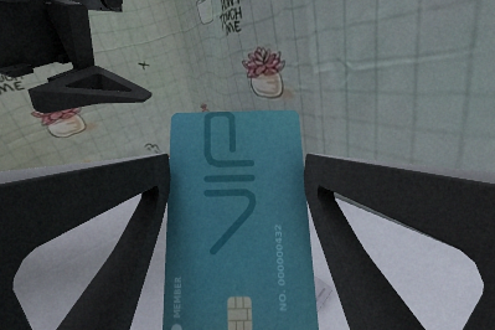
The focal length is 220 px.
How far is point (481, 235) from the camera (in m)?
0.03
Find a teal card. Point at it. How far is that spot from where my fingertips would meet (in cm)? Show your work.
Where the fingertips would meet: at (237, 169), depth ≈ 8.9 cm
Teal card: at (245, 267), depth ≈ 8.2 cm
Forward = object depth - fingertip depth = 8.2 - 8.9 = -0.7 cm
Right of the fingertips ≈ 0.3 cm
Down from the fingertips ≈ 3.5 cm
Straight-line distance = √(forward² + right² + down²) = √((-0.7)² + 0.3² + 3.5²) = 3.6 cm
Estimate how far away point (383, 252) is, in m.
0.24
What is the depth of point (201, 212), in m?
0.09
